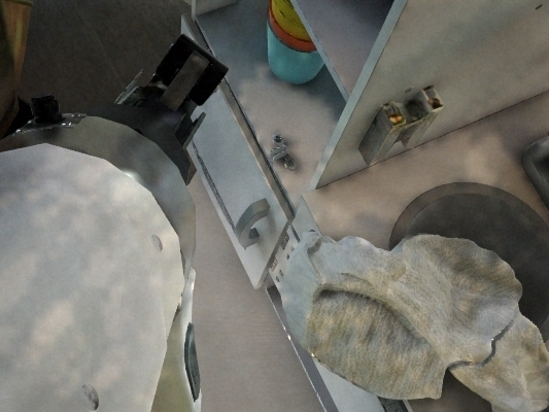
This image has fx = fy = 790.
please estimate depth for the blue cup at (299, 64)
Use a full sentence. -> The distance from the camera to the blue cup at (299, 64) is 0.765 m.
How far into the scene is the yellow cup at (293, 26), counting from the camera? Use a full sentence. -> From the viewpoint of this photo, the yellow cup at (293, 26) is 0.704 m away.
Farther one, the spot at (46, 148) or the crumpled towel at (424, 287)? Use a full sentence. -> For the spot at (46, 148) versus the crumpled towel at (424, 287), the deeper object is the crumpled towel at (424, 287).
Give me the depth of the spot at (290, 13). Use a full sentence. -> The distance between the lens and the spot at (290, 13) is 0.692 m.
